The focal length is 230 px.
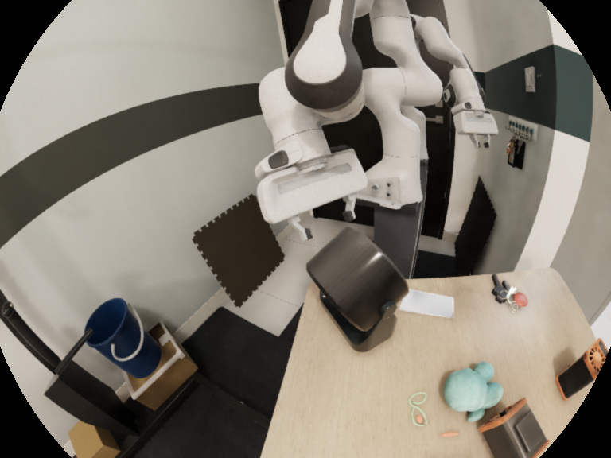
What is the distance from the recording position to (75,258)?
2.066 feet

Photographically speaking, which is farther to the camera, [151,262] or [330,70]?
[151,262]

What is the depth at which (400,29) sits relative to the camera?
14.06 inches

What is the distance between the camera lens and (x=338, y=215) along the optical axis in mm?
2152

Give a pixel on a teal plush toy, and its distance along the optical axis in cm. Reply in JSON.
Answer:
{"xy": [460, 387], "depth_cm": 20.7}

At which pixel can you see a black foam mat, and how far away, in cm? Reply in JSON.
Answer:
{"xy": [480, 217], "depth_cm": 107.4}

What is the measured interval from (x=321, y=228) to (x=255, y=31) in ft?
5.98

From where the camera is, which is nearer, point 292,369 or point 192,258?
point 292,369

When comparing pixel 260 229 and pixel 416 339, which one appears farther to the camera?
pixel 260 229

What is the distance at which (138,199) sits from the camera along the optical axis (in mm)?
891

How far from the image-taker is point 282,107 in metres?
0.32

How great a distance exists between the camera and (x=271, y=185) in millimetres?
331

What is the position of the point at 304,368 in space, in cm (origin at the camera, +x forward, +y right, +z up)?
(33.1, -0.2, -23.6)

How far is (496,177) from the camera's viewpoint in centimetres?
88.5

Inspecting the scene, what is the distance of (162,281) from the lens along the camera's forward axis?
107.0cm

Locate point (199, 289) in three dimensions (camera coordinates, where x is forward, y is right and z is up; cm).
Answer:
(130.6, -68.3, -39.2)

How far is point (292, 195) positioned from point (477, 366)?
1.352 feet

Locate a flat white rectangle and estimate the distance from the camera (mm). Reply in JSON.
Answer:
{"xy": [418, 300], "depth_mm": 404}

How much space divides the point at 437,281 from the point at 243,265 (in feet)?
4.17

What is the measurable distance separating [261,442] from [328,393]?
831mm

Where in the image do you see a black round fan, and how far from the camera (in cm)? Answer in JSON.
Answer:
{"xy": [368, 285], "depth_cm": 27.3}
